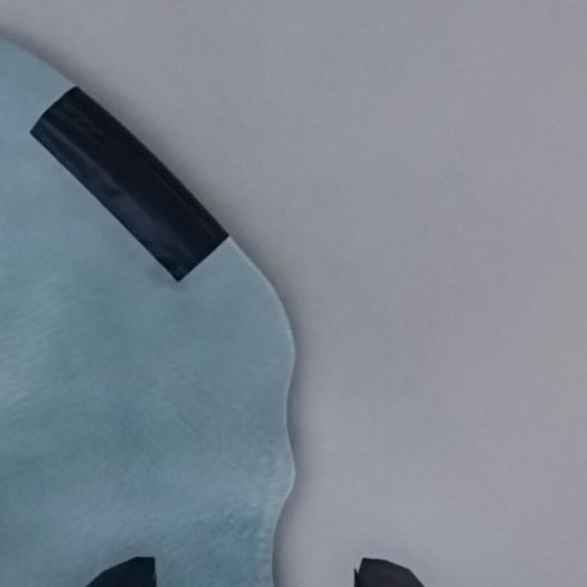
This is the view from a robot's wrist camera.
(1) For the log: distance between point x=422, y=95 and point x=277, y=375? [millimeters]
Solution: Just about 71mm.
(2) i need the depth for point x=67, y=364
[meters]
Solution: 0.210m or so.
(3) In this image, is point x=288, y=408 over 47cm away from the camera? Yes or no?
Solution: no
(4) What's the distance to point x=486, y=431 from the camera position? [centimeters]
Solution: Its depth is about 21.8cm.
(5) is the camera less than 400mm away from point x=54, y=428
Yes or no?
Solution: yes
